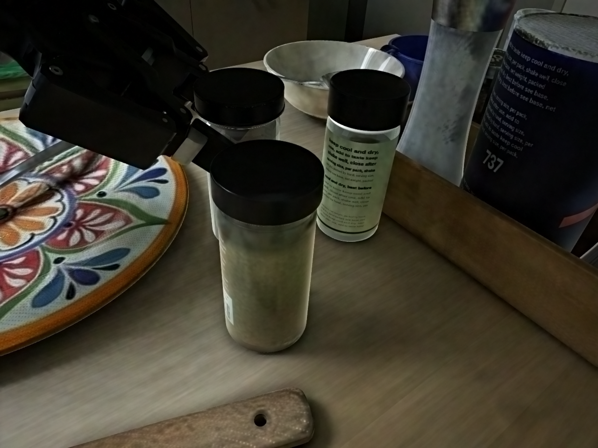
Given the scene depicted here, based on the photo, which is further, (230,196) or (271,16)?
(271,16)

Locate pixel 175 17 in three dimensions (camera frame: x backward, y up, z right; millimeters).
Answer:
(-1762, 815, -486)

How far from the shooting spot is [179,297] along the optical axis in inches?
10.81

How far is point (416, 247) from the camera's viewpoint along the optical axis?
1.063 ft

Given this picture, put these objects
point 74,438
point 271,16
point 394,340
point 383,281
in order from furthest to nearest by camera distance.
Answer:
point 271,16
point 383,281
point 394,340
point 74,438

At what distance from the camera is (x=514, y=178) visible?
0.867ft

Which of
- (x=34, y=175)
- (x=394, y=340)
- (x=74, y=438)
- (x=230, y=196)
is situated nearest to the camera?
(x=230, y=196)

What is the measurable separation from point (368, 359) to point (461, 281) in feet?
0.309

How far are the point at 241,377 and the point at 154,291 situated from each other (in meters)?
0.082

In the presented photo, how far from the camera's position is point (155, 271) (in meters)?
0.291

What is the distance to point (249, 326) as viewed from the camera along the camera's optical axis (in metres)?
0.233

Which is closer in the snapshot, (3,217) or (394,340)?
(394,340)

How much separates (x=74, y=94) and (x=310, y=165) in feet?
0.332

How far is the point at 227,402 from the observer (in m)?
0.224

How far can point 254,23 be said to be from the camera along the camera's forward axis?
198.5 cm

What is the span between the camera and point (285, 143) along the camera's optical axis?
0.215m

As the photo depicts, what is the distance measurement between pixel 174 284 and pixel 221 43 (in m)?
1.869

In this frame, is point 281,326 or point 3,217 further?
point 3,217

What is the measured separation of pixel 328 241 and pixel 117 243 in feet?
0.465

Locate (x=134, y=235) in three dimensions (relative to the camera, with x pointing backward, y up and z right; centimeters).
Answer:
(-29.2, -0.8, -10.7)

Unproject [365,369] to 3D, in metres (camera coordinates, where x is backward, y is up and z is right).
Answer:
(-0.244, -0.079, 0.036)

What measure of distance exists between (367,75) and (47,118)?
181 mm

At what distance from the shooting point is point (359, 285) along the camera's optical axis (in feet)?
0.956
